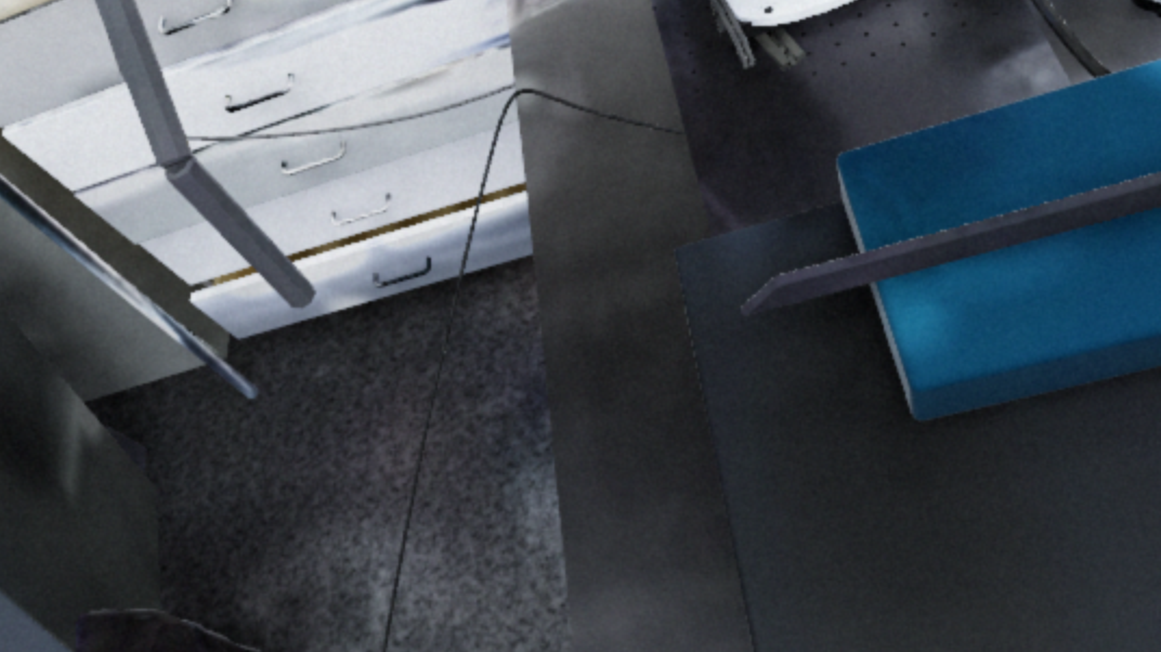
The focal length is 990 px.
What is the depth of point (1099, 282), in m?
0.536
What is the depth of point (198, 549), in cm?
180.7
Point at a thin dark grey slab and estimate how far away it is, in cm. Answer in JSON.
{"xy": [1045, 219], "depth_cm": 54.3}
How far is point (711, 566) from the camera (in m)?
0.702
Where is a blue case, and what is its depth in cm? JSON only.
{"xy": [1144, 304], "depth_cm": 52.3}
